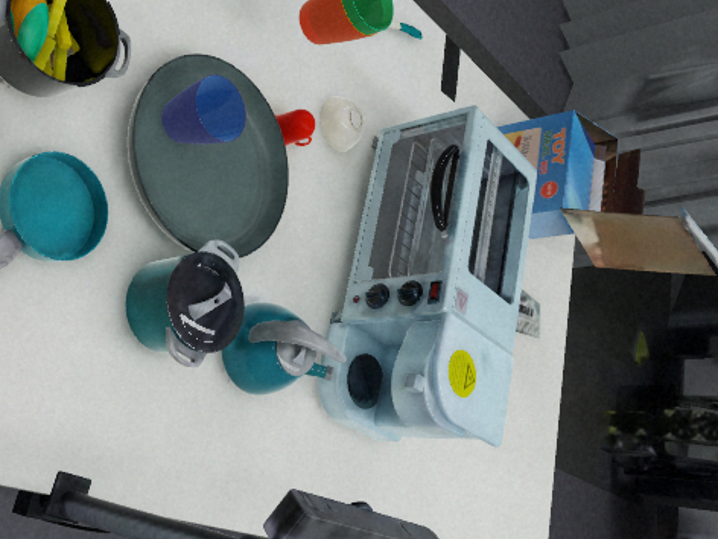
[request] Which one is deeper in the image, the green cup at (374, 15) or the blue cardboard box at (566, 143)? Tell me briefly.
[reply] The blue cardboard box, it's more distant.
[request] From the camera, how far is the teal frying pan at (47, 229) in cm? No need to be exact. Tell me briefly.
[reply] The teal frying pan at (47, 229) sits about 89 cm away.
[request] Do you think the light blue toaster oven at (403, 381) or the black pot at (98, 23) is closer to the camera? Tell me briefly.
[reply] I'd say the black pot.
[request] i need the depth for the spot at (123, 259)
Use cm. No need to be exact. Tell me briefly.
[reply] It's about 97 cm away.
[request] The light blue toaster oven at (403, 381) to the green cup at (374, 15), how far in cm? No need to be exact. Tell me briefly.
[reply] It's about 45 cm.
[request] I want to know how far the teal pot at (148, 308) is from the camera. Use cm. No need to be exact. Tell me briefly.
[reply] 93 cm from the camera.
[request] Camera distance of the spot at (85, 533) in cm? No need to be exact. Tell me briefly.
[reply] Around 176 cm.
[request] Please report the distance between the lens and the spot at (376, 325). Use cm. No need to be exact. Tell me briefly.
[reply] Around 120 cm.
